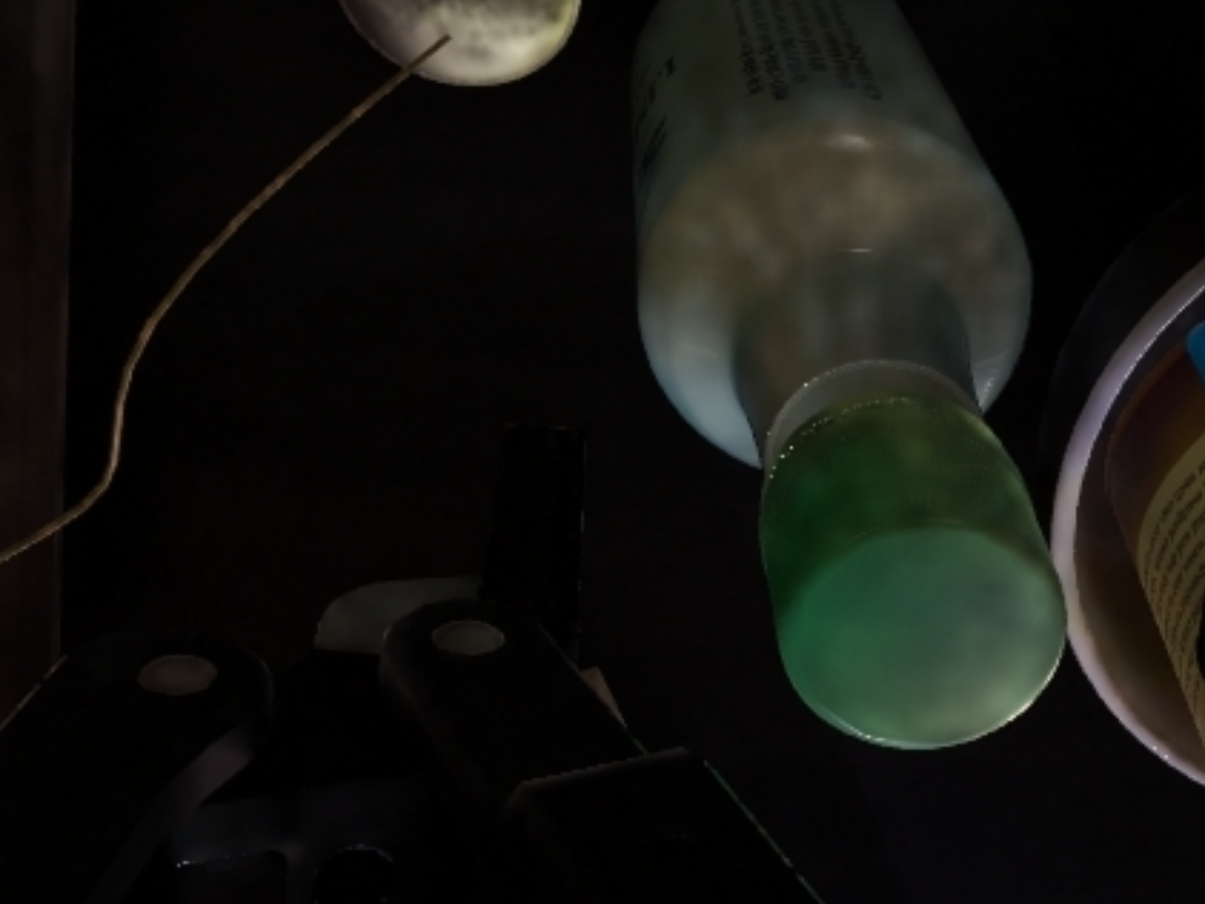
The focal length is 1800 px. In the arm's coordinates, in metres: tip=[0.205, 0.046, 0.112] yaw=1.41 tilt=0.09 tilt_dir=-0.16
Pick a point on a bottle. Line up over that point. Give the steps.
Bottle: pixel (825, 267)
Spot straight below the gripper: (864, 440)
Error right in the image ≈ -0.004 m
Error up in the image ≈ 0.011 m
Image right, in the arm's axes = (cos(yaw), sin(yaw)) = (cos(1.41), sin(1.41)) = (0.160, 0.987)
Image up, in the arm's axes = (-sin(yaw), cos(yaw)) = (-0.987, 0.160)
Move = error right · image right + error up · image up = -0.004 · (0.160, 0.987) + 0.011 · (-0.987, 0.160) = (-0.011, -0.002) m
Target = tip + move = (0.205, 0.046) + (-0.011, -0.002) = (0.194, 0.044) m
Length of the move = √((-0.011)² + (-0.002)²) = 0.011 m
Already lined up (within 0.02 m)? 0.011 < 0.02, so yes
